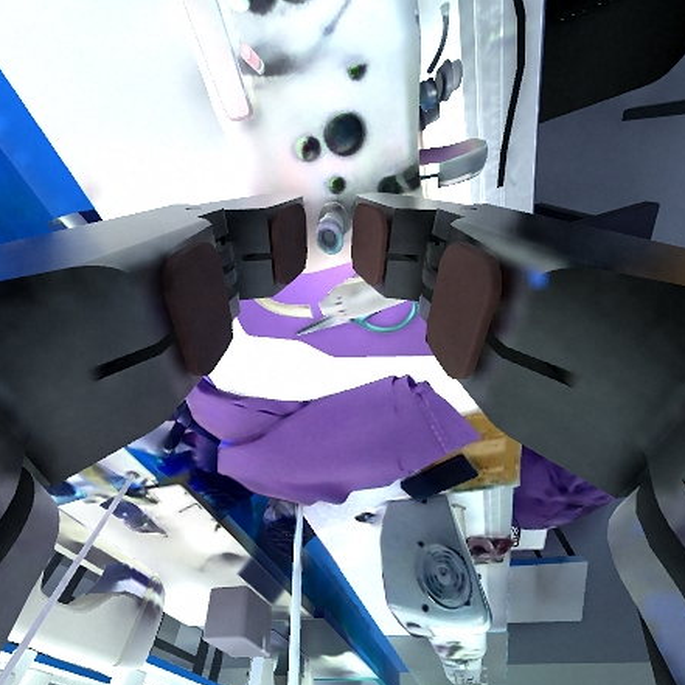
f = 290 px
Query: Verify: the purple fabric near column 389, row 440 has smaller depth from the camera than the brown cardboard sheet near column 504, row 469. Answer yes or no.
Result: Yes
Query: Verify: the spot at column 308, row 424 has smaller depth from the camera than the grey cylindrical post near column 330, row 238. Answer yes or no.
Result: No
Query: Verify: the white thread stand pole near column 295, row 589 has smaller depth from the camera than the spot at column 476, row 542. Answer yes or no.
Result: Yes
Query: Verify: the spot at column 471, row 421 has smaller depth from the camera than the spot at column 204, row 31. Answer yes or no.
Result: No
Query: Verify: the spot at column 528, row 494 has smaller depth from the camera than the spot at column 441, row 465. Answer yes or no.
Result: No
